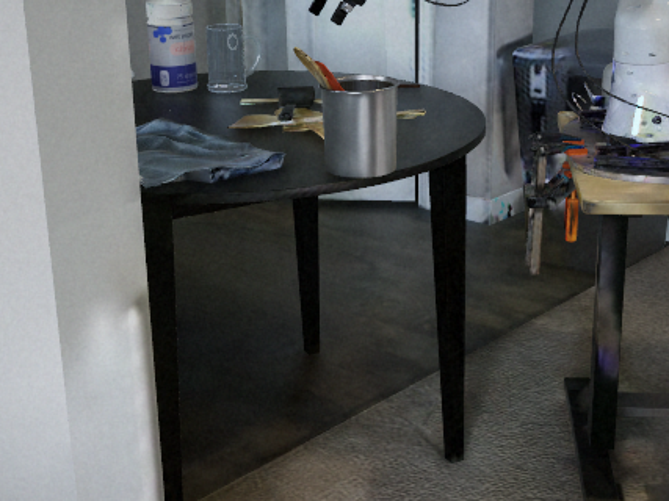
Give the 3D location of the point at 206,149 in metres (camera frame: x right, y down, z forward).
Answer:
(-0.245, -0.192, 2.327)

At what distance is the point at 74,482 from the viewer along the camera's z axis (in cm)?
158.3

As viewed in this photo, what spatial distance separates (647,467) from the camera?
269.2cm

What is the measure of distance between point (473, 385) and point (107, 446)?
5.301 ft

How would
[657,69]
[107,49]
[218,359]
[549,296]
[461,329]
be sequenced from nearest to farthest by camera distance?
[107,49], [657,69], [461,329], [218,359], [549,296]

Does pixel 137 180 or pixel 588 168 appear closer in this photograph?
pixel 137 180

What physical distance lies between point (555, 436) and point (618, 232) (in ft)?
2.026

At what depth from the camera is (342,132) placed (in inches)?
85.10

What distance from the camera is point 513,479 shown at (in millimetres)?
2654

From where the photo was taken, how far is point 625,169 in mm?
2235

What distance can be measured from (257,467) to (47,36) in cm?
152.0

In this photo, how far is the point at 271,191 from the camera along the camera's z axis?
213.0cm

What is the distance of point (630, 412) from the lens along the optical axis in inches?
109.49

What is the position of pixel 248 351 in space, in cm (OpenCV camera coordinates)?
(-23.4, 27.4, 331.9)

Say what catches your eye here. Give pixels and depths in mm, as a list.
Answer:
- blue-grey cloth (188, 149): 2338 mm
- clear glass mug (231, 58): 2856 mm
- white tub (163, 22): 2838 mm
- silver metal container (345, 115): 2147 mm
- black spatula (307, 99): 2740 mm
- wooden spatula (257, 122): 2554 mm

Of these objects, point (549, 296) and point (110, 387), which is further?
point (549, 296)

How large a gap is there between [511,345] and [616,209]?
126.0 cm

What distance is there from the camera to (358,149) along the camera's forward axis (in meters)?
2.164
